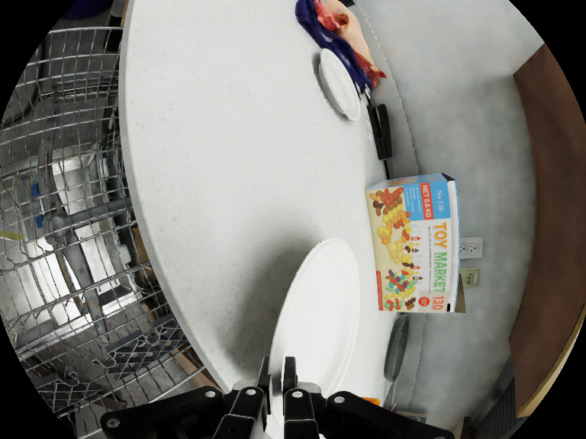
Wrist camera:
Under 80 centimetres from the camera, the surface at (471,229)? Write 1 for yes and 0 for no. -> 1
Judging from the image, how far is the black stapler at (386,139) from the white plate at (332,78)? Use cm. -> 25 centimetres
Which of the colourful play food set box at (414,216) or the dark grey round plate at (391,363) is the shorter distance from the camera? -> the colourful play food set box
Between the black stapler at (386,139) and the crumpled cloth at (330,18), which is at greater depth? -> the black stapler
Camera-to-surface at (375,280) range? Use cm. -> 42 centimetres
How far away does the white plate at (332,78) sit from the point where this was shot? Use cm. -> 34 centimetres
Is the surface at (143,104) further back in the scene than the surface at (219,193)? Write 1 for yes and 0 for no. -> 0
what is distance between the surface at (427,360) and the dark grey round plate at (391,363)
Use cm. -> 41 centimetres
